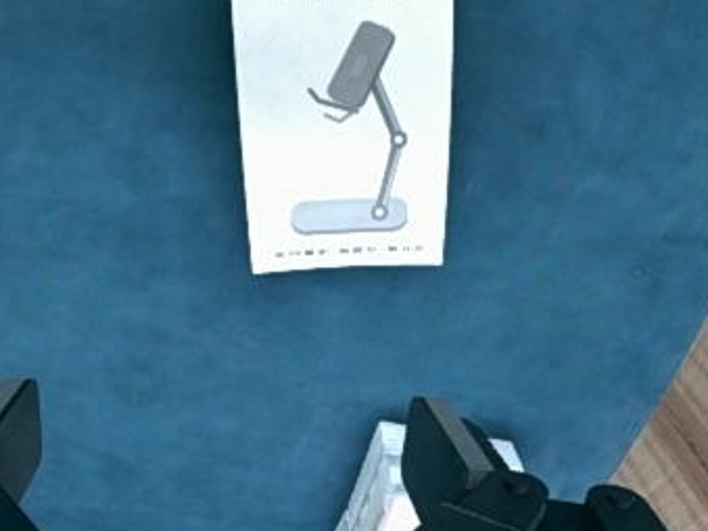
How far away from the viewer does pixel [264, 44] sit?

around 19.2 cm

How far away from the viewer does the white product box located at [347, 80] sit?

around 20.1 cm

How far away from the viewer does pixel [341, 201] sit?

around 21.8 cm

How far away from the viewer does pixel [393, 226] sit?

around 22.4 cm

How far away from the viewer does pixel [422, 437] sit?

around 13.9 cm

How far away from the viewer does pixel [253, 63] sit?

around 19.3 cm

